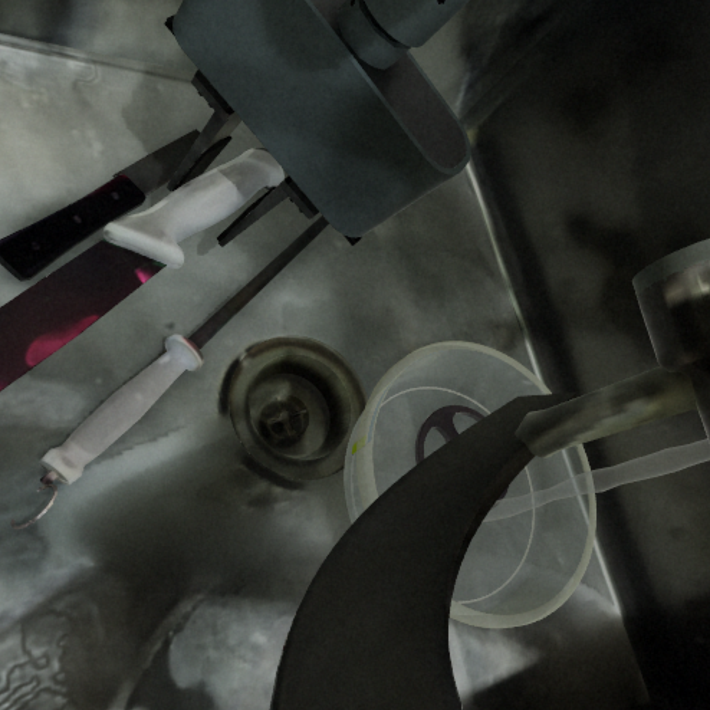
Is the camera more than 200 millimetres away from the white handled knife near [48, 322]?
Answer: yes
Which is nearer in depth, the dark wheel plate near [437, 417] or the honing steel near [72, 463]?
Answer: the honing steel
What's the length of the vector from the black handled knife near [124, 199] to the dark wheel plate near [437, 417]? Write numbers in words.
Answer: three hundred eight millimetres
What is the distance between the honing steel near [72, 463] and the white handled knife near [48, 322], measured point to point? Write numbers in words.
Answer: eighty-eight millimetres
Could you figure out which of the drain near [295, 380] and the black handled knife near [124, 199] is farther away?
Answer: the drain
